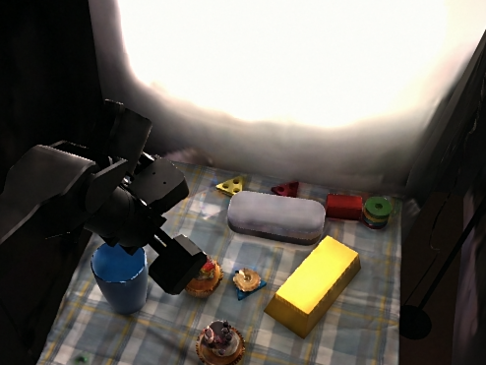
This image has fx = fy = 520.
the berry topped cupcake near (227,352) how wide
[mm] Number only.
67
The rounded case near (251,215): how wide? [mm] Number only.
78
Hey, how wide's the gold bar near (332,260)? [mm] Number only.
77
